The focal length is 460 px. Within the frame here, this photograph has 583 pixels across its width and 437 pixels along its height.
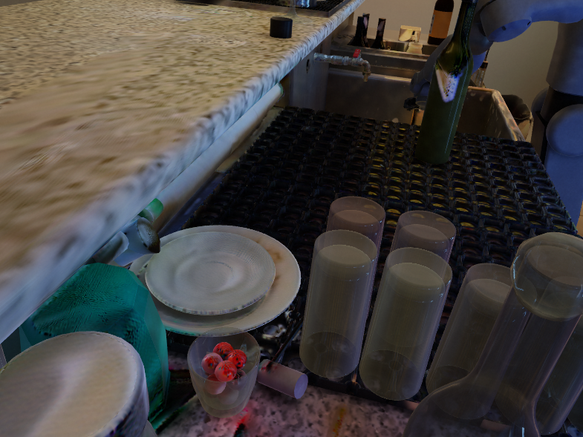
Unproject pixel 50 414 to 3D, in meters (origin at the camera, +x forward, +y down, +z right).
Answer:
(0.218, 0.092, -0.114)

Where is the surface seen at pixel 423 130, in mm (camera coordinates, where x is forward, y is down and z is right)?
(894, -173, 262)

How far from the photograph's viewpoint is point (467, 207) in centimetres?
79.2

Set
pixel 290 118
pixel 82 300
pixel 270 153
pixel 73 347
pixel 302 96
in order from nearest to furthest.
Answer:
pixel 73 347 → pixel 82 300 → pixel 270 153 → pixel 290 118 → pixel 302 96

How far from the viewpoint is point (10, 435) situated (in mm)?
208

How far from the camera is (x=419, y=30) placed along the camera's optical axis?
189.7 centimetres

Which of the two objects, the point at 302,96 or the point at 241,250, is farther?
the point at 302,96

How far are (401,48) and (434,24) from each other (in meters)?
0.171

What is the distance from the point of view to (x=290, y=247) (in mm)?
648

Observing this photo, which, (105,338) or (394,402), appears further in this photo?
(394,402)

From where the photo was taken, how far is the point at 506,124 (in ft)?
4.384

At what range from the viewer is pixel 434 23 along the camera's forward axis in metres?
1.880

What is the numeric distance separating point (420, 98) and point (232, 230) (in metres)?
0.854

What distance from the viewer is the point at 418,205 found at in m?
0.774

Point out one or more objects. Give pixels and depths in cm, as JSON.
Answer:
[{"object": "clear glass carafe", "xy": [480, 409], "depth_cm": 26.5}, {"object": "glass jar", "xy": [91, 423], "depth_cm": 21.5}, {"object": "green bottle", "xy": [451, 58], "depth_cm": 80.7}, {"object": "upturned glass", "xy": [348, 254], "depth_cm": 40.1}]

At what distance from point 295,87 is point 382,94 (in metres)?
0.606

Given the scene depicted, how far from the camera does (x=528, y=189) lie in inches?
34.14

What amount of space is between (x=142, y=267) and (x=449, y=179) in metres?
0.588
